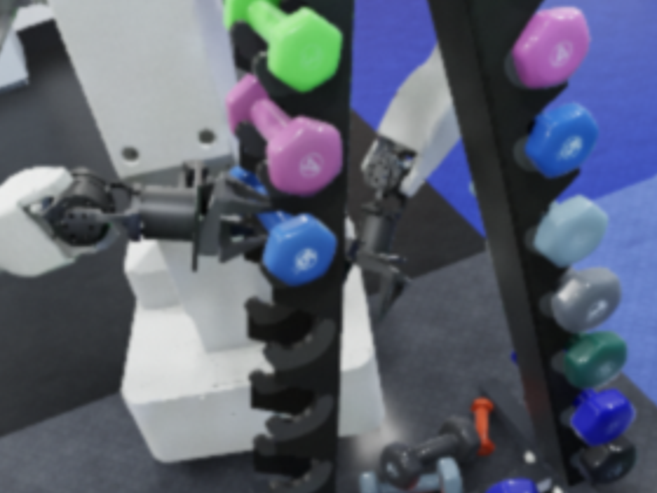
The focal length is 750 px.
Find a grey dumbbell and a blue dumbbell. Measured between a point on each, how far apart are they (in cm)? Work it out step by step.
Grey dumbbell: pixel (395, 468), depth: about 135.1 cm
Blue dumbbell: pixel (294, 247), depth: about 75.2 cm
Offset across the image: about 37.7 cm
Depth offset = 135.1 - 75.2 = 59.9 cm
Total distance = sqrt(offset across the image^2 + depth offset^2) = sqrt(37.7^2 + 59.9^2) = 70.8 cm
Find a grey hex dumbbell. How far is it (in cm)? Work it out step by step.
Position in the image: (571, 308)
Edges: (551, 299), (621, 299)
Size in pixels = 621 - 551 = 70 px
Real size: about 8.7 cm
Distance from the camera = focal length * real size / size in pixels = 750 * 8.7 / 70 = 93.2 cm
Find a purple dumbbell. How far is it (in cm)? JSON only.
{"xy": [292, 142], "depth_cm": 68.7}
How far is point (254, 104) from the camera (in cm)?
78.8
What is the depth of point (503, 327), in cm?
169.5
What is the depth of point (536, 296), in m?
0.976
